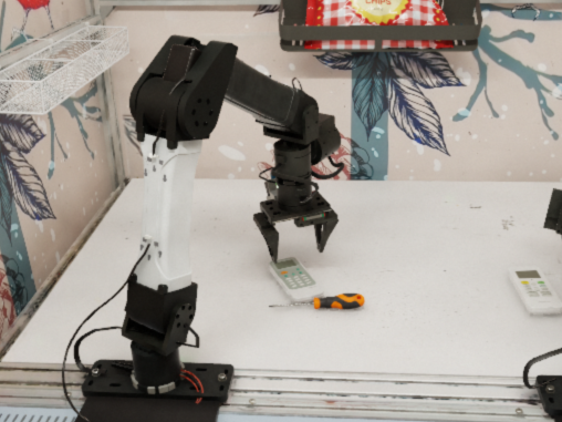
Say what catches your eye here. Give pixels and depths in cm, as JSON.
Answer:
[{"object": "white remote control", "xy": [527, 277], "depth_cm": 117.5}, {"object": "black basket", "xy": [297, 9], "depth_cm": 147.7}]

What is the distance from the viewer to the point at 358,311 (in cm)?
112.8

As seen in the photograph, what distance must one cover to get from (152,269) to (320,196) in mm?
367

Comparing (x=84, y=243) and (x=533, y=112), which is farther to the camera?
(x=533, y=112)

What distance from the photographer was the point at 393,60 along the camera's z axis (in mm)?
1557

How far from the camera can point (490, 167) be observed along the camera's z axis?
1.63 metres

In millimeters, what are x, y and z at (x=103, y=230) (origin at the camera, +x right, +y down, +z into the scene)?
(-353, 40, 1419)

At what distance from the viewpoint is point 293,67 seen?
62.28 inches

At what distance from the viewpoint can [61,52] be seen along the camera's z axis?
4.663 ft

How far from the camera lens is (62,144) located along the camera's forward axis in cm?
142.9

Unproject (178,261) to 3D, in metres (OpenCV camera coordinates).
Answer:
(-0.131, 0.065, 0.906)

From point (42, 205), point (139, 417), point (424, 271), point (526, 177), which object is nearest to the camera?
point (139, 417)

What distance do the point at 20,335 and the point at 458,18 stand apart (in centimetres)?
103.1

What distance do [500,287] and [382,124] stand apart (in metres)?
0.56

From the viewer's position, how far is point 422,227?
4.570 feet

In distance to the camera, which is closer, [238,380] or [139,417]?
[139,417]

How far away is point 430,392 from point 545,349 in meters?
0.21

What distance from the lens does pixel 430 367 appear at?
3.260 feet
